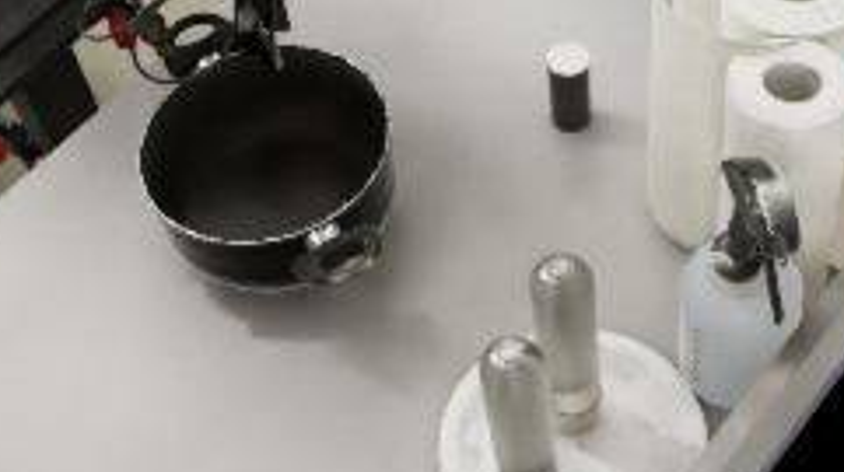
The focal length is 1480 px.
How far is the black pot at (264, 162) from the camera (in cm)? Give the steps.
Physical span: about 25.1 cm
Opposite edges: (136, 154), (395, 179)
Apparent span = sqrt((395 - 136)^2 + (179 - 154)^2) = 260 px
Distance = focal length * physical span / apparent span = 1480 * 25.1 / 260 = 142.9 cm
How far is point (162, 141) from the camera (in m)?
1.45
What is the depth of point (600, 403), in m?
1.25
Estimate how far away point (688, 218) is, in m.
1.33
